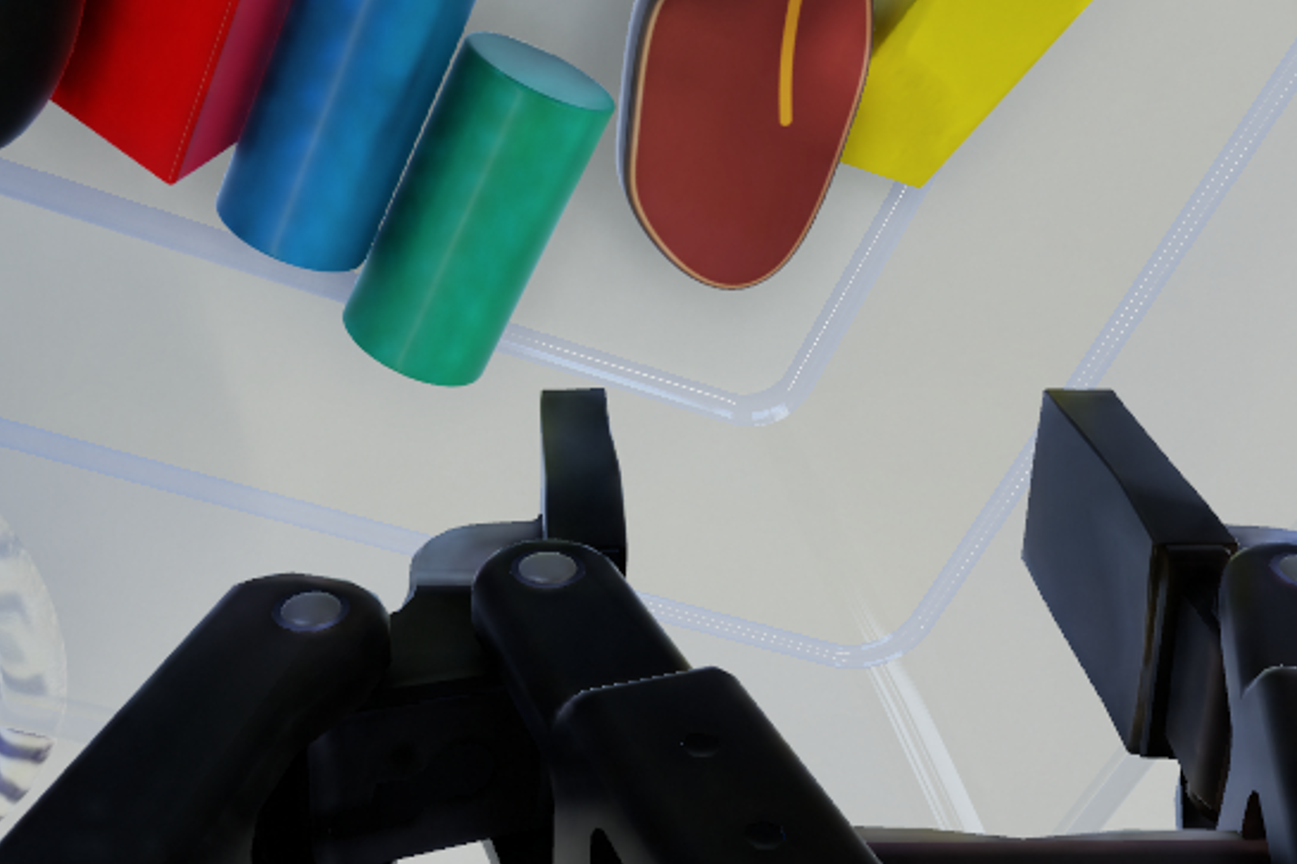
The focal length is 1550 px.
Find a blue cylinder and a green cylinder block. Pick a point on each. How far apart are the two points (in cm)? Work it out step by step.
Blue cylinder: pixel (341, 27), depth: about 25.3 cm
Green cylinder block: pixel (512, 115), depth: about 26.4 cm
Gap across the image: about 3.1 cm
Depth gap = 26.4 - 25.3 = 1.1 cm
Distance = sqrt(gap across the image^2 + depth gap^2) = sqrt(3.1^2 + 1.1^2) = 3.3 cm
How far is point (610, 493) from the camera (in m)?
0.141
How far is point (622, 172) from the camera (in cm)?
29.2
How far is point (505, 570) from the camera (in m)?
0.123
